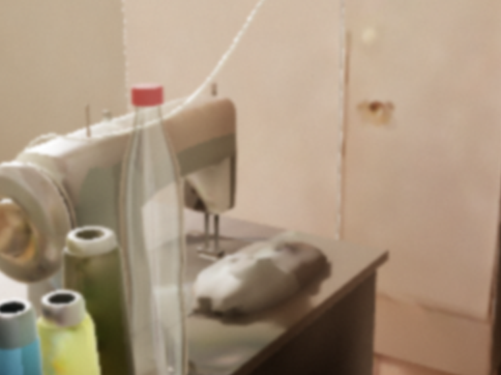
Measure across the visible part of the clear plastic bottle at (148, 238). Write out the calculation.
Physical size ≈ 6.2 cm
Opposite edges: (121, 239), (185, 237)
Apparent size = √((185 − 121)² + (239 − 237)²) = 64 px
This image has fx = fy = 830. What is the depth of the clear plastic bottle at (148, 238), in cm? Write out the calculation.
Distance = focal length × physical size / apparent size = 830 × 6.2 / 64 = 80.4 cm
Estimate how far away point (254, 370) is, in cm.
94.3
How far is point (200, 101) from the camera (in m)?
1.103
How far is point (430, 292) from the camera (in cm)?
178.6
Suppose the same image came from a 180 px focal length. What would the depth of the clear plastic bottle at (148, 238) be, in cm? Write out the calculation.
Distance = focal length × physical size / apparent size = 180 × 6.2 / 64 = 17.4 cm
